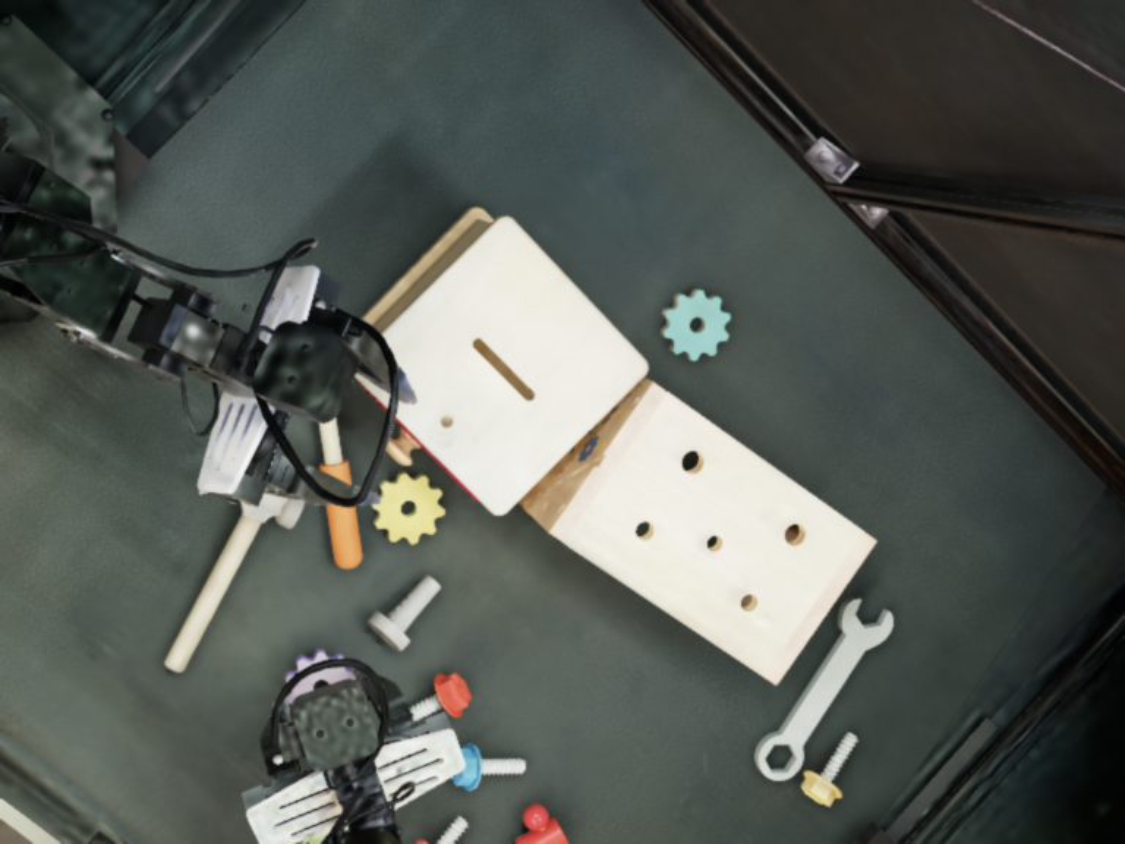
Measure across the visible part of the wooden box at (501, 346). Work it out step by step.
True size ≈ 17.7 cm
Edges: (391, 457), (569, 279)
Apparent size = √((569 - 391)² + (457 - 279)²) = 252 px
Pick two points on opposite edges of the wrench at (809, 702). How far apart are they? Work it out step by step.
True size ≈ 14.1 cm
Edges: (763, 773), (862, 624)
Apparent size = √((862 - 763)² + (773 - 624)²) = 179 px
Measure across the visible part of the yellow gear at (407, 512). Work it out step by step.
True size ≈ 4.5 cm
Edges: (405, 537), (410, 477)
Apparent size = √((410 - 405)² + (537 - 477)²) = 60 px
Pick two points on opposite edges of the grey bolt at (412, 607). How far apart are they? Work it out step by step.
True size ≈ 5.7 cm
Edges: (382, 637), (437, 583)
Apparent size = √((437 - 382)² + (637 - 583)²) = 77 px
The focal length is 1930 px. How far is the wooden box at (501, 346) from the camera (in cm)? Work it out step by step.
Distance from the camera = focal length × true size / apparent size = 1930 × 17.7 / 252 = 135.6 cm
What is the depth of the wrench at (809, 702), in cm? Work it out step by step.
Distance from the camera = focal length × true size / apparent size = 1930 × 14.1 / 179 = 152.0 cm
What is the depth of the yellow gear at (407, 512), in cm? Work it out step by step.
Distance from the camera = focal length × true size / apparent size = 1930 × 4.5 / 60 = 144.8 cm
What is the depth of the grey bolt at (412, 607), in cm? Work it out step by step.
Distance from the camera = focal length × true size / apparent size = 1930 × 5.7 / 77 = 142.9 cm
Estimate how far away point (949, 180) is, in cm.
125.6
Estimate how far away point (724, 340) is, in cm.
145.2
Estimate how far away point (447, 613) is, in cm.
144.7
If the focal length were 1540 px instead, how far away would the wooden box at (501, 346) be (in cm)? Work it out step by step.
Distance from the camera = focal length × true size / apparent size = 1540 × 17.7 / 252 = 108.2 cm
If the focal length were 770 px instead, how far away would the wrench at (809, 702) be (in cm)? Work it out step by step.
Distance from the camera = focal length × true size / apparent size = 770 × 14.1 / 179 = 60.7 cm
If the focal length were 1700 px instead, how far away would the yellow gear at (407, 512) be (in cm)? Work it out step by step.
Distance from the camera = focal length × true size / apparent size = 1700 × 4.5 / 60 = 127.5 cm
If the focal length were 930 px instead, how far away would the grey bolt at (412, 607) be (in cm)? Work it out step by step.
Distance from the camera = focal length × true size / apparent size = 930 × 5.7 / 77 = 68.8 cm
